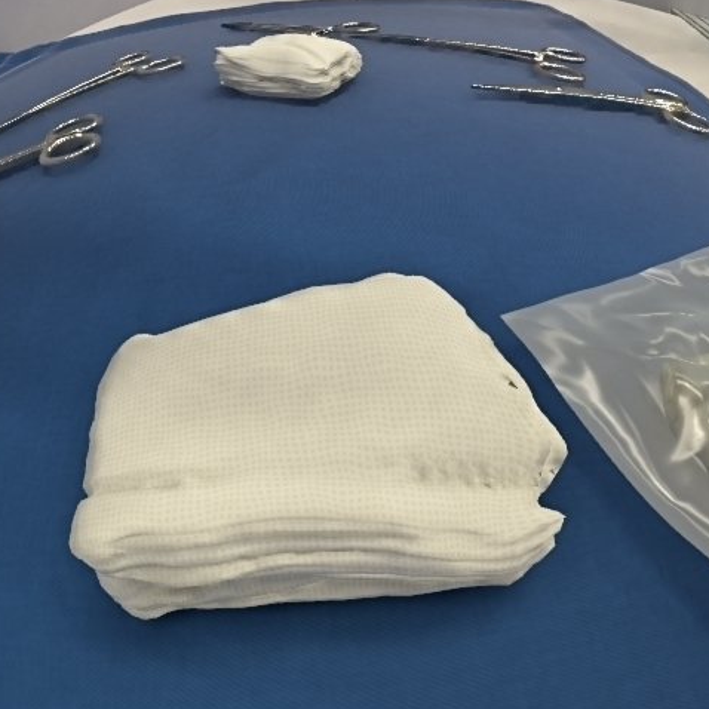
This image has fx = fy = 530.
nearer of the point at [63, 525] and the point at [159, 236]: The point at [63, 525].
distance between the point at [6, 524] and the point at [601, 651]: 0.117 m.
the silver long clamp seen at [123, 66] to the point at [159, 236] straight line: 0.231 m.
the silver long clamp seen at [123, 66] camera distance: 0.299 m.
sensor-to-point at [6, 524] distance: 0.092 m.
nearest pick (the point at [542, 457], the point at [214, 287]): The point at [542, 457].
dist the point at [214, 287] to the point at [63, 525]: 0.073 m.
